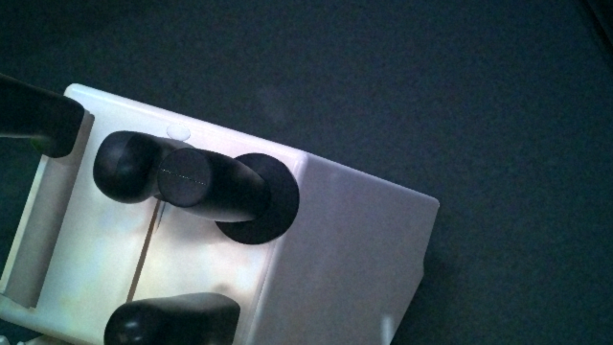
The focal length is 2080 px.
Q1. Please determine how far apart the knife @ (x=124, y=168) and the spot at (x=460, y=114) are. Write numbers in words.
A1. twenty-four centimetres

Q2. How much is the distance from the spot at (x=329, y=296) to the toy sharpening steel @ (x=205, y=186)? Write numbers in words.
A2. eleven centimetres

Q3. Range to the knife @ (x=124, y=168)? Write numbers in words.
A3. forty-eight centimetres

Q4. What depth does the camera see the toy sharpening steel @ (x=205, y=186) at? Write numbers in words.
A4. forty-eight centimetres

Q5. What's the 3D distance the spot at (x=42, y=214) to the spot at (x=350, y=255)? Write numbers in words.
A5. nine centimetres

Q6. The spot at (x=460, y=114) is how far from the camera? Write numbers in words.
A6. seventy centimetres

Q7. I need the actual distance from the spot at (x=105, y=133) to the spot at (x=240, y=189), not the on-screen one. Write numbers in words.
A7. six centimetres

